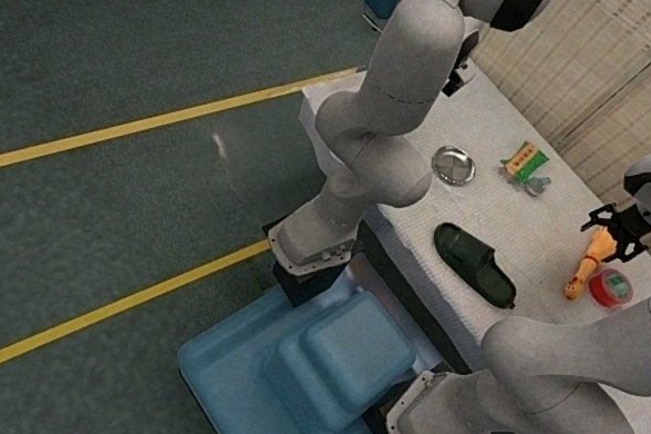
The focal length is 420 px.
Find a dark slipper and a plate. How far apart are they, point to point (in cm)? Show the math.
Dark slipper: at (489, 284), depth ≈ 110.7 cm
Plate: at (453, 167), depth ≈ 127.3 cm
Difference in the image plane ≈ 34.4 cm
Depth difference = 127.3 - 110.7 = 16.6 cm
Total distance = √(difference in the image plane² + depth difference²) = √(34.4² + 16.6²) = 38.2 cm
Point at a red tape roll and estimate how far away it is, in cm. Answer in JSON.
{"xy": [622, 283], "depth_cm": 119.4}
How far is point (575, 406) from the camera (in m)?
0.604
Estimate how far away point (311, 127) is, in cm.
129.9
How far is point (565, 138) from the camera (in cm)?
147.7
